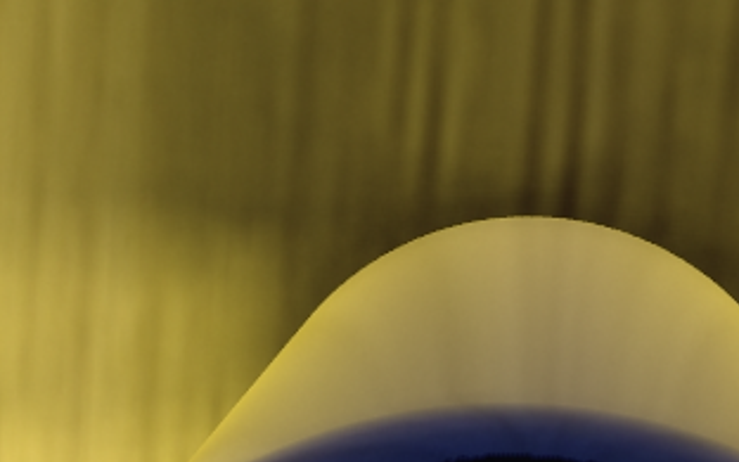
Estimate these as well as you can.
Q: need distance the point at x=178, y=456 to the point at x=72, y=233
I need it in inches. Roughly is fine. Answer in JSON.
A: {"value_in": 1}
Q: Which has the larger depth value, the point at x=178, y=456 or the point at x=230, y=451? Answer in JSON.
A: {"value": "point at x=178, y=456"}
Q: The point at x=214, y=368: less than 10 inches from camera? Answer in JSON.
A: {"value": true}
